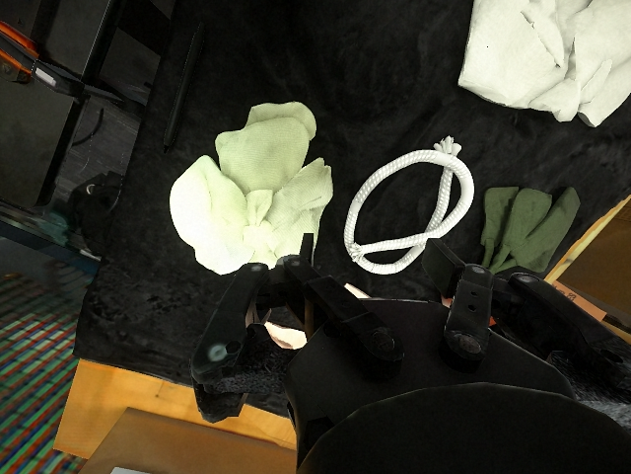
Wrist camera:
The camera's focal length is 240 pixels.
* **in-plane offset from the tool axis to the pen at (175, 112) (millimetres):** left by 201, up by 93
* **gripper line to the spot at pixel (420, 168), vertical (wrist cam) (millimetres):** up by 30
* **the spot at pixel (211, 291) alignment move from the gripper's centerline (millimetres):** left by 196, down by 145
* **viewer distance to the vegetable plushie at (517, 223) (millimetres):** 303
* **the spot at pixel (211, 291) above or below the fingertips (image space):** below
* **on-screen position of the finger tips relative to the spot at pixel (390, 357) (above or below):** above
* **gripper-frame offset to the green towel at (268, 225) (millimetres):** left by 95, down by 27, forward by 99
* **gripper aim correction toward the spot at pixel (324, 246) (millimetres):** left by 29, down by 74
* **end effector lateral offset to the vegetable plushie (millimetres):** right by 212
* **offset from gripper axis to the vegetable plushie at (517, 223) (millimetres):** right by 212, down by 33
